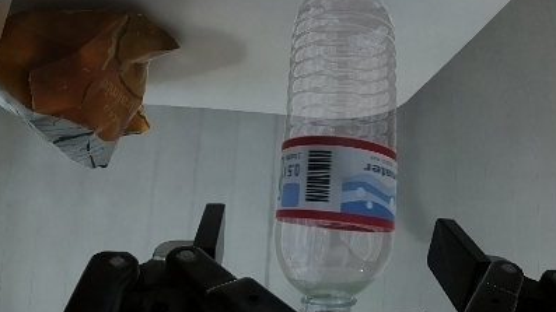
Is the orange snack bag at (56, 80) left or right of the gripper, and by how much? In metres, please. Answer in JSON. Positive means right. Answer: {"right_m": -0.164}
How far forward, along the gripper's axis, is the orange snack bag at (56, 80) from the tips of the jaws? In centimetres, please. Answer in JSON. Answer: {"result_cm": 9.7}
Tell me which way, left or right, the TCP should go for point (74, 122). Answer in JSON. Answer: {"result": "left"}
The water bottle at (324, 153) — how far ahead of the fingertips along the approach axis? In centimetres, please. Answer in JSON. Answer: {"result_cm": 3.4}
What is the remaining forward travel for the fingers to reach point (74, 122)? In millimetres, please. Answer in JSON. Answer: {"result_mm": 112}
